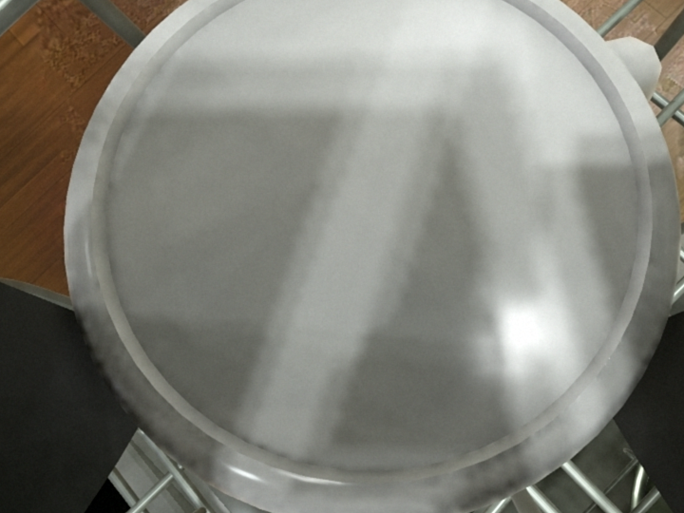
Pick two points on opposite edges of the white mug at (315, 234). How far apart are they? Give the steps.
Physical span ≈ 7.4 cm
Edges: (63, 234), (680, 234)
Apparent span = 680 - 63 = 617 px
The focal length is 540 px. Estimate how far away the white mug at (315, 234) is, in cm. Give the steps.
Distance from the camera = focal length * physical span / apparent span = 540 * 7.4 / 617 = 6.5 cm
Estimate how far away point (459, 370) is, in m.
0.062
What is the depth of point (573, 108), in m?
0.071
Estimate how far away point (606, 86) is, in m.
0.072
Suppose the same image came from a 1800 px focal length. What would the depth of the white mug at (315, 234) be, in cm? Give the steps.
Distance from the camera = focal length * physical span / apparent span = 1800 * 7.4 / 617 = 21.6 cm
